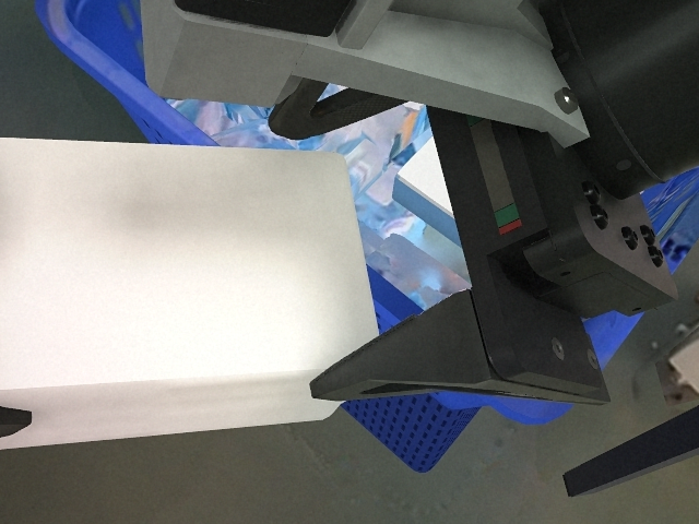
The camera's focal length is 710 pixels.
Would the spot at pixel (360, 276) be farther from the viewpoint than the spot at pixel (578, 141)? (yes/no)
yes

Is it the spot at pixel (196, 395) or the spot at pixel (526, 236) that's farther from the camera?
the spot at pixel (196, 395)

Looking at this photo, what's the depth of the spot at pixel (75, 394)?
20 cm

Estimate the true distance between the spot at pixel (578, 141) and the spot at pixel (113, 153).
15 cm

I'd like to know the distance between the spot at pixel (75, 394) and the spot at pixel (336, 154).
12 cm

